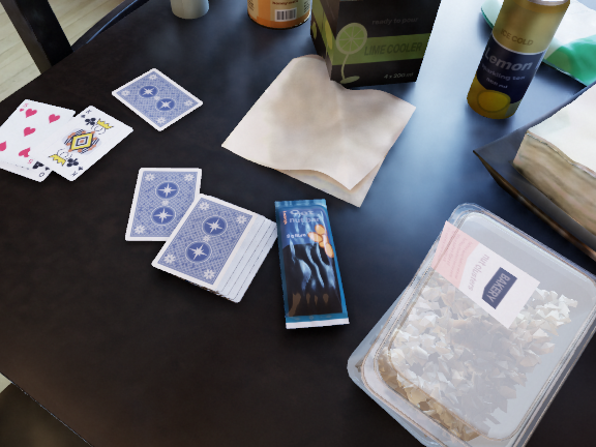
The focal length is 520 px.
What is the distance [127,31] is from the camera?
2.154ft

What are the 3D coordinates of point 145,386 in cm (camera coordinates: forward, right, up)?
(39.7, -11.8, -12.6)

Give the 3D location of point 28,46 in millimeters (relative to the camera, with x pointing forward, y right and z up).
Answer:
(619, -325, 214)

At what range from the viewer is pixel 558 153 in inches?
17.85

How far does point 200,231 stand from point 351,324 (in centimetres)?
15.9

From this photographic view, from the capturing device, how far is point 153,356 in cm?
41.1

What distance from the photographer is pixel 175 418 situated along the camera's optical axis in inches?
15.13

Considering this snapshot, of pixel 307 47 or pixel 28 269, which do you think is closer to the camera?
pixel 28 269

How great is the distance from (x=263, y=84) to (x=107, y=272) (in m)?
0.287

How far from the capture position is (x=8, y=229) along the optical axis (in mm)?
476

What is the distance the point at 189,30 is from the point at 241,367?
1.483 ft

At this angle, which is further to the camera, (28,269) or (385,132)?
(385,132)

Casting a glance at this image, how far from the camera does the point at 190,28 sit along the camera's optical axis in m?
0.665

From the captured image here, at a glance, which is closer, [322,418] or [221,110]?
[322,418]

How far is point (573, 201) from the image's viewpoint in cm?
46.8

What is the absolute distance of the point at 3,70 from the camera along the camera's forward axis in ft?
5.669

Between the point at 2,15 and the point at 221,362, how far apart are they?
203.1 cm
